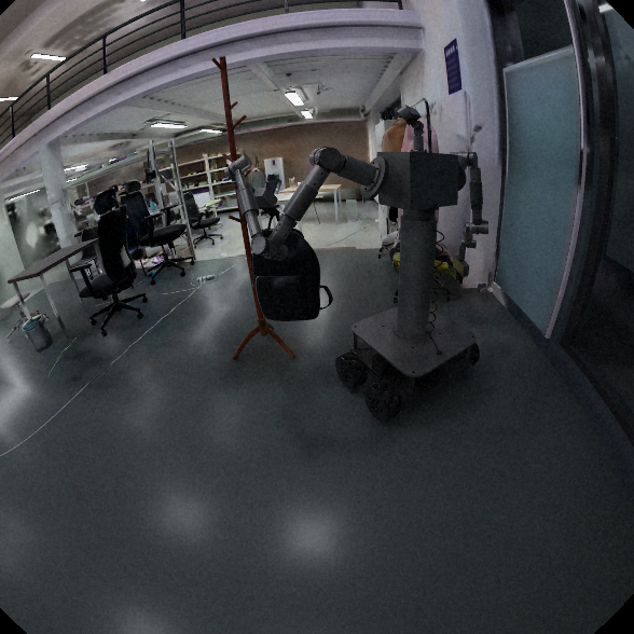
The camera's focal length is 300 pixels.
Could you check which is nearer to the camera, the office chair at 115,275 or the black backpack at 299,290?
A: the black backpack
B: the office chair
A: the black backpack

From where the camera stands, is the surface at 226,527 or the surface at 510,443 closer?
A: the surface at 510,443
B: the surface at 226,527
B: the surface at 226,527

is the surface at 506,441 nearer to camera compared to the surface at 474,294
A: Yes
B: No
A: Yes

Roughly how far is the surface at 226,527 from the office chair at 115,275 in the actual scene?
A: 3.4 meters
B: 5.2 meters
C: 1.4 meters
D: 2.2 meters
D: 2.2 meters

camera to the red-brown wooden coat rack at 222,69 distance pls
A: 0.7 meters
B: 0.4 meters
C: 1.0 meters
C: 1.0 meters

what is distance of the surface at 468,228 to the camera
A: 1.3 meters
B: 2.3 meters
A: 1.3 meters

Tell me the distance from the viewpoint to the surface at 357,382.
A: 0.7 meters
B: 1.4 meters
B: 1.4 meters

